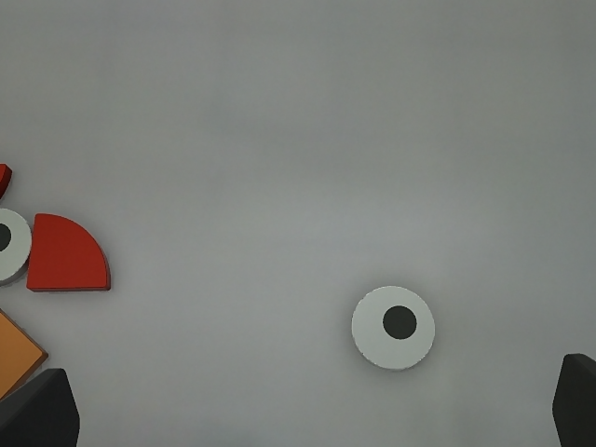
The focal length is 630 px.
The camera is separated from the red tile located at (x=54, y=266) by 7.6 in.
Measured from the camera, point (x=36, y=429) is 3.8 in away.
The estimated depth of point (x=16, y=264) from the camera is 7.6 in.
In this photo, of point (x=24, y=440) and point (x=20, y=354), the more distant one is point (x=20, y=354).
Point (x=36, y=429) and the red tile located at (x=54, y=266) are 4.1 in apart.
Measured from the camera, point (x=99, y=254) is 7.6 in away.
